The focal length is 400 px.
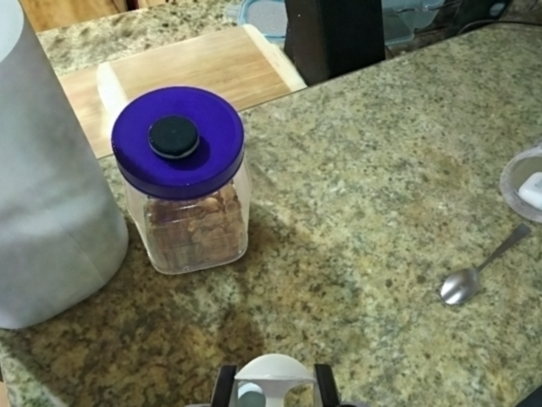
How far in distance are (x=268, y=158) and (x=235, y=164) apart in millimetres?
216

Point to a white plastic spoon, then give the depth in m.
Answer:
(279,367), 0.146 m

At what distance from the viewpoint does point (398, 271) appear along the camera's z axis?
48.1 centimetres

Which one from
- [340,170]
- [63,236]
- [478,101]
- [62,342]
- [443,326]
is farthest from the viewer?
[478,101]

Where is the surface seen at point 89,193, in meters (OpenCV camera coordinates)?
(-0.157, -0.008, 0.344)

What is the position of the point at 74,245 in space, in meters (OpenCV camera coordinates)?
(-0.174, 0.037, 0.353)

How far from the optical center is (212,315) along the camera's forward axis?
0.436m

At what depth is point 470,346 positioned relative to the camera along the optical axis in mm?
440

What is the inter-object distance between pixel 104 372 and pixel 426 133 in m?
0.532

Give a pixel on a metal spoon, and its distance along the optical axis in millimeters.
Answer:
[457, 287], 463 millimeters

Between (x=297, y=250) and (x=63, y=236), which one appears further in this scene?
(x=297, y=250)

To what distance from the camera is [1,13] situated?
239 millimetres

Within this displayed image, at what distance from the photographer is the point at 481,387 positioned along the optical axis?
0.418m

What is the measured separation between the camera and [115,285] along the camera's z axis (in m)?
0.445

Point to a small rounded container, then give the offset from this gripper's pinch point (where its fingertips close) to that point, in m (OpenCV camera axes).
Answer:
(534, 187), offset (0.353, -0.099, 0.360)

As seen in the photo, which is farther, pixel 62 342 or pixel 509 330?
pixel 509 330

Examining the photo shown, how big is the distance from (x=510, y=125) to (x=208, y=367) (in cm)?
57.8

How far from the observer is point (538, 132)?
625mm

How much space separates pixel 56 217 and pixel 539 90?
0.758 m

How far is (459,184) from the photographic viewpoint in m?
0.558
